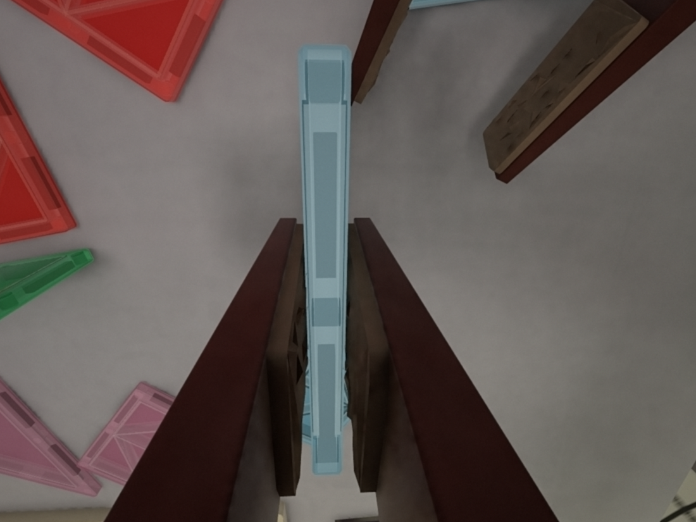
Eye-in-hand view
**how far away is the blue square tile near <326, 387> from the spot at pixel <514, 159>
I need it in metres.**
Roughly 0.073 metres in a straight line.

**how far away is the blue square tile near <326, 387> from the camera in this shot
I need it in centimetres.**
Estimated at 5.6 centimetres.

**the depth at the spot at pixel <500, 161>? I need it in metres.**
About 0.087 metres.

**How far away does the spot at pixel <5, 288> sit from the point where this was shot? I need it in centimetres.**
10.6 centimetres.

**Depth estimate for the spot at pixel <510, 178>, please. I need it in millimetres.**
Depth: 88 millimetres.

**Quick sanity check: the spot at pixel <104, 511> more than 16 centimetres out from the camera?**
yes

